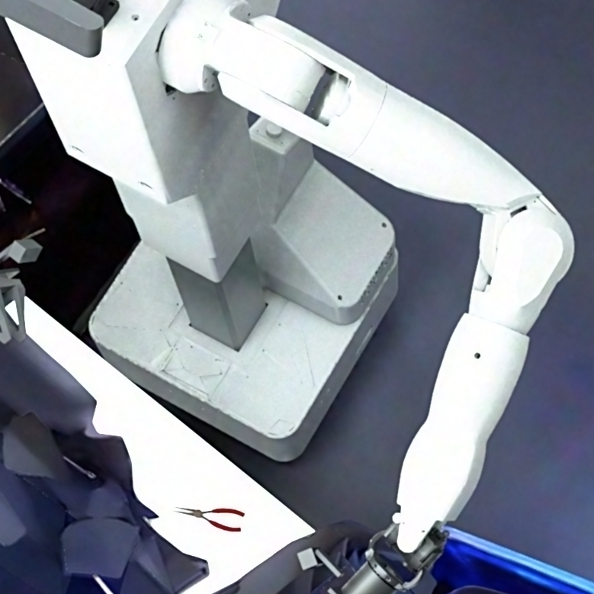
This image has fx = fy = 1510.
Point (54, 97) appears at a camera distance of 2.09 m.
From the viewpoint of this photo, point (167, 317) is 3.17 m away.
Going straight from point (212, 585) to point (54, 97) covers 0.79 m.
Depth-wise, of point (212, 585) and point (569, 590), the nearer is point (212, 585).
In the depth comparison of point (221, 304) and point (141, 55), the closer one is point (141, 55).
